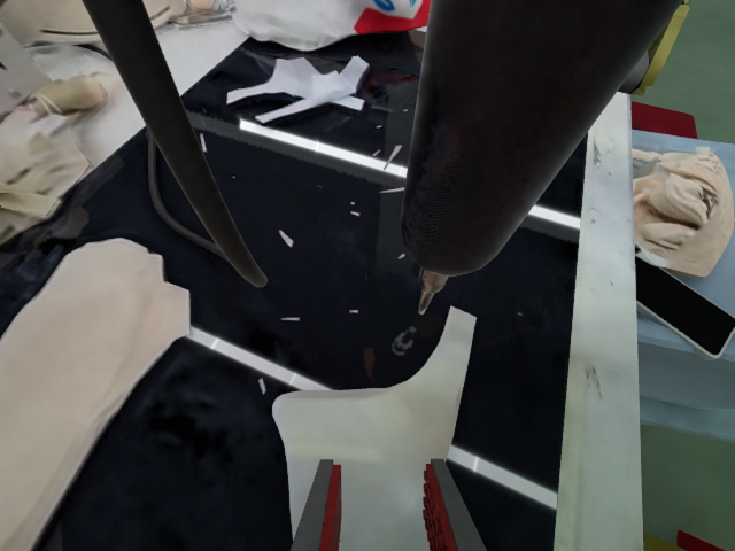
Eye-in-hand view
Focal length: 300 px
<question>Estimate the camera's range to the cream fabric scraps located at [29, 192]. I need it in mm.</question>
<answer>240 millimeters</answer>
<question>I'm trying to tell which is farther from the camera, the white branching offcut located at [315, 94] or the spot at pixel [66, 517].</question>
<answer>the white branching offcut located at [315, 94]</answer>
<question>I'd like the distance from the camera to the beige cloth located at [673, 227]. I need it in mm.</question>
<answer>369 millimeters</answer>
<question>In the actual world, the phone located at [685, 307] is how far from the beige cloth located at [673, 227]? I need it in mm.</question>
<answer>99 millimeters</answer>
